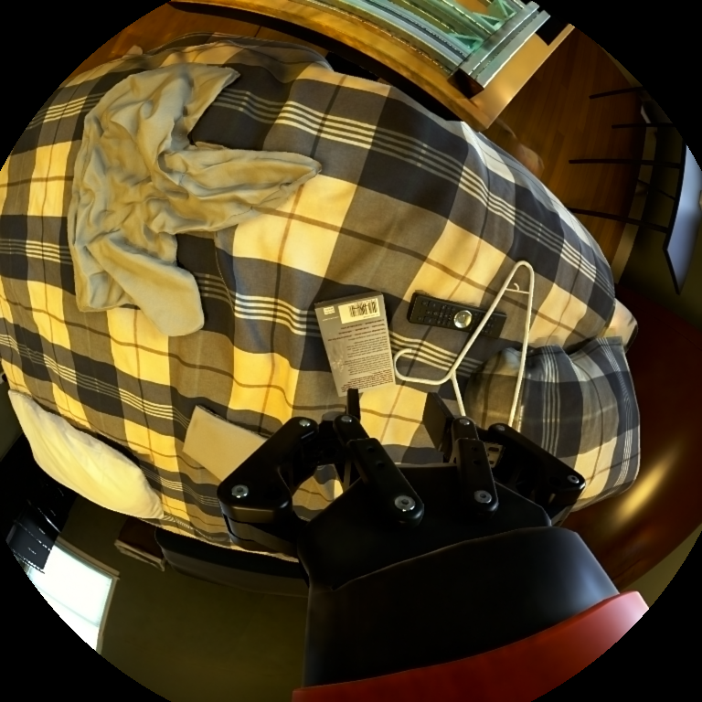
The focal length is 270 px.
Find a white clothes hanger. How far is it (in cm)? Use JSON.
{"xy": [452, 373], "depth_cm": 44.6}
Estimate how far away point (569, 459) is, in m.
0.377
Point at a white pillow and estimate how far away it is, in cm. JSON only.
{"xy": [94, 471], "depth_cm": 48.0}
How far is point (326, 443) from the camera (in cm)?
11.3
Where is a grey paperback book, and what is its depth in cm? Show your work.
Pixel: (358, 340)
Edges: (326, 350), (389, 337)
Size in pixels = √((389 − 326)² + (350 − 337)²) = 64 px
Actual size ≈ 10.3 cm
Depth = focal length × actual size ÷ size in pixels = 270 × 10.3 ÷ 64 = 43.5 cm
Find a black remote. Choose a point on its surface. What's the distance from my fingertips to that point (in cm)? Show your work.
Where the fingertips would meet: at (391, 402), depth ≈ 16.9 cm
Black remote: at (431, 305), depth ≈ 41.6 cm
Ahead = object depth − fingertip depth = 41.6 − 16.9 = 24.7 cm
Right of the fingertips ≈ 10.3 cm
Down from the fingertips ≈ -10.4 cm
Distance = √(ahead² + right² + down²) = √(24.7² + 10.3² + (-10.4)²) = 28.7 cm
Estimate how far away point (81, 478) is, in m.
0.477
